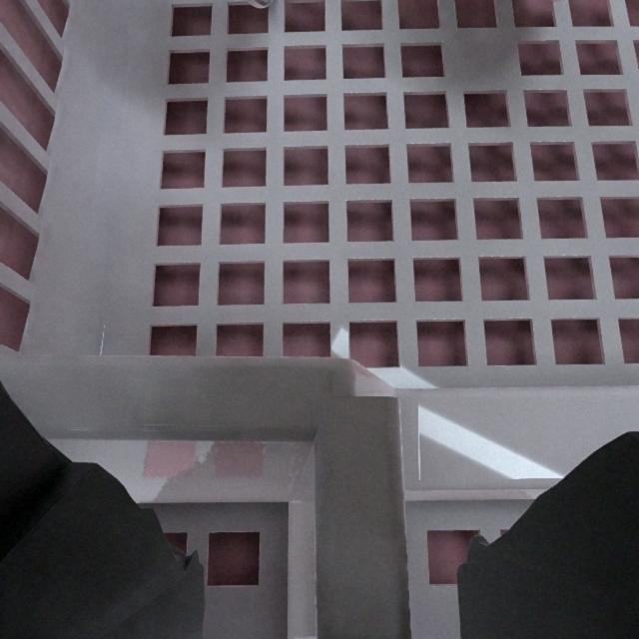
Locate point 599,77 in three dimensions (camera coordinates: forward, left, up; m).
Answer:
(0.207, -0.093, 0.081)

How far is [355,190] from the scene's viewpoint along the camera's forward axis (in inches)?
7.73

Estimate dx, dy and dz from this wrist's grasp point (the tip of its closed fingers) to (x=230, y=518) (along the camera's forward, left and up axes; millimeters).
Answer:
(66, 28, -19)

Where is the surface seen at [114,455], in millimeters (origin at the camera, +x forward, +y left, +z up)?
(99, 33, -22)

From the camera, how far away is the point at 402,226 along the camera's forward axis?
19.3cm

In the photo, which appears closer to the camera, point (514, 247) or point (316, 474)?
point (316, 474)

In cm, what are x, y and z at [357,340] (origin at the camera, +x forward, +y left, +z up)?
(19.9, -1.2, -0.7)

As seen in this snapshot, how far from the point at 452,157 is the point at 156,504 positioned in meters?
0.138

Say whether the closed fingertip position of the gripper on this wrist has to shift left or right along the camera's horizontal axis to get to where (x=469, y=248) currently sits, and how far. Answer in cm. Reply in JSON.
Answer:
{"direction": "right", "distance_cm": 4.3}

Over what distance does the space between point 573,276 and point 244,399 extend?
0.154 metres

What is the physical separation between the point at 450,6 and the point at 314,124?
0.062 m

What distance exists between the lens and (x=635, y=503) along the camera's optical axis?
0.051m

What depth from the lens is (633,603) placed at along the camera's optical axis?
52 millimetres

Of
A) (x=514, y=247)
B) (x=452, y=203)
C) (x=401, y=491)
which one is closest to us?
(x=401, y=491)

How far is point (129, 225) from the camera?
0.642 feet

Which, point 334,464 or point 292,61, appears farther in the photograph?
point 292,61

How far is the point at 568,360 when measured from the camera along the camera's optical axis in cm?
19.7

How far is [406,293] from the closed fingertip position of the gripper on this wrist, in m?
0.096

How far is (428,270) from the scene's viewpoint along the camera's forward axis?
206mm

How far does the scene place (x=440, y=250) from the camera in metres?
0.190

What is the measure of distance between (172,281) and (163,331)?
0.058ft

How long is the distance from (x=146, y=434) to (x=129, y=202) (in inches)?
5.08

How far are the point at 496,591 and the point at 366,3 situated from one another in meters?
0.220

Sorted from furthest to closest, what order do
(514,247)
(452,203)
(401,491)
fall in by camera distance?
(452,203)
(514,247)
(401,491)

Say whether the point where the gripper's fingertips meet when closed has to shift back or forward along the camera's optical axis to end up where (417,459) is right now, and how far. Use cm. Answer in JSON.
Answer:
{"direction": "forward", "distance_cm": 4.2}

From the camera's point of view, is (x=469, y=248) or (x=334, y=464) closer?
(x=334, y=464)

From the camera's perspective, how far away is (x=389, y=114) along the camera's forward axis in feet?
0.669
